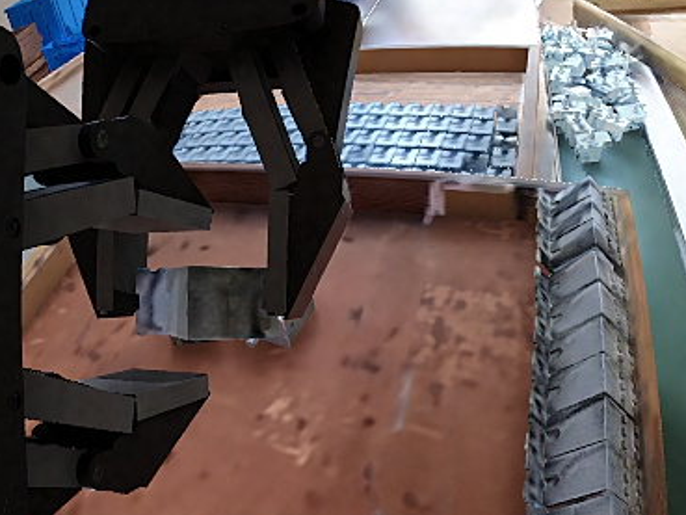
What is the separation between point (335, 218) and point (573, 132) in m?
0.541

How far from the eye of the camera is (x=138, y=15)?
6.89 inches

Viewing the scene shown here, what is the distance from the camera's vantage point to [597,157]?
24.32 inches

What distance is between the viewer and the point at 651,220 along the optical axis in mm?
541

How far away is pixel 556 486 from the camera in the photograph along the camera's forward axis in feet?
0.711

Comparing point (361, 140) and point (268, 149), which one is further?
point (361, 140)

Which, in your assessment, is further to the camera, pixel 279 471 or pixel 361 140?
pixel 361 140

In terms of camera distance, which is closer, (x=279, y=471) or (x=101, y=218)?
(x=101, y=218)

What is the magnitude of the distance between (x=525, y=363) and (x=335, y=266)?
5.38 inches

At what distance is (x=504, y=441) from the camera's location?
26.8 centimetres

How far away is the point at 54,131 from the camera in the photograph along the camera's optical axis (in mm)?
108

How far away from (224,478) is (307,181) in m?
0.166

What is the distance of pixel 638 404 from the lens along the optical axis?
0.240m

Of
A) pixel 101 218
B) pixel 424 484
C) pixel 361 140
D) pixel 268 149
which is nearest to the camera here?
pixel 101 218

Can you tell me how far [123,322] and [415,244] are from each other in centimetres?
19.5

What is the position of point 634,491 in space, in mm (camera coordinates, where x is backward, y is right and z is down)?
(-207, 117, 94)

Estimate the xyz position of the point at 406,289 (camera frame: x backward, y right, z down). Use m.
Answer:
(-0.357, 0.038, 0.019)

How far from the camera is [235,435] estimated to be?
29.1cm

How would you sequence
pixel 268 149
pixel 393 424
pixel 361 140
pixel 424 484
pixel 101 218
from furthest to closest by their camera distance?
pixel 361 140, pixel 393 424, pixel 424 484, pixel 268 149, pixel 101 218

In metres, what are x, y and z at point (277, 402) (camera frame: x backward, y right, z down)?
(-0.304, -0.035, 0.074)

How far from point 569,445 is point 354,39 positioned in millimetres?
178

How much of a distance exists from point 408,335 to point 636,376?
0.417 feet

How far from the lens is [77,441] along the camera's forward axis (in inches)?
4.98
